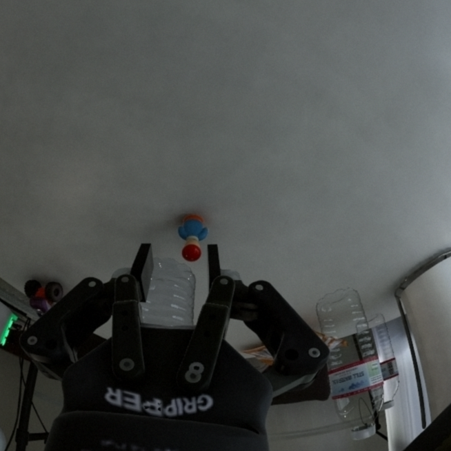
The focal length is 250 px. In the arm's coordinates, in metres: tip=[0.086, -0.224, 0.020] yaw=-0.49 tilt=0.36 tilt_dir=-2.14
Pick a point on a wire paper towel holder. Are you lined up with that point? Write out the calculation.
Wire paper towel holder: pixel (403, 318)
Spot straight below the gripper: (181, 230)
Offset right in the image ≈ 0.337 m
Offset up in the image ≈ -0.164 m
Image right, in the arm's axes = (cos(yaw), sin(yaw)) = (cos(-0.49), sin(-0.49)) = (0.882, -0.471)
Image up, in the arm's axes = (-sin(yaw), cos(yaw)) = (0.471, 0.882)
Move = offset right × image right + offset up × image up = 0.337 × (0.882, -0.471) + (-0.164) × (0.471, 0.882) = (0.220, -0.303) m
Target = tip + move = (0.086, -0.224) + (0.220, -0.303) = (0.306, -0.527) m
Distance to move = √(0.220² + (-0.303)²) = 0.374 m
Lined up (within 0.02 m)? 0.374 ≥ 0.02, so no
